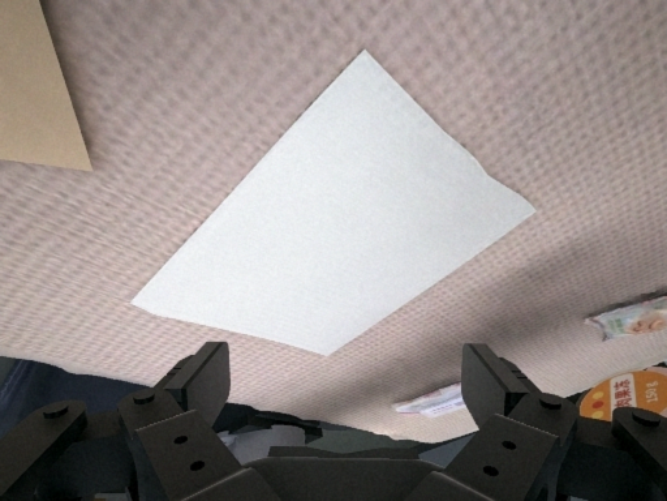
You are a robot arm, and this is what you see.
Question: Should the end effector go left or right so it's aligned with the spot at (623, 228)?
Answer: Right.

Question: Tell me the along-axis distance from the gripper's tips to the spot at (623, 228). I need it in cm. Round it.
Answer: 25 centimeters.

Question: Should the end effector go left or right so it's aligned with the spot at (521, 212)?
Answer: Right.

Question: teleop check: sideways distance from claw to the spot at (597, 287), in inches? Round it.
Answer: 12 inches right.

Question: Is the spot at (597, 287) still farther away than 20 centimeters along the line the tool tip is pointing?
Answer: Yes.

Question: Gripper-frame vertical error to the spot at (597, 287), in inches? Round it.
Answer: 2 inches down.

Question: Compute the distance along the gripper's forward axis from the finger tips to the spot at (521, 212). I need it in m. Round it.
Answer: 0.20 meters.

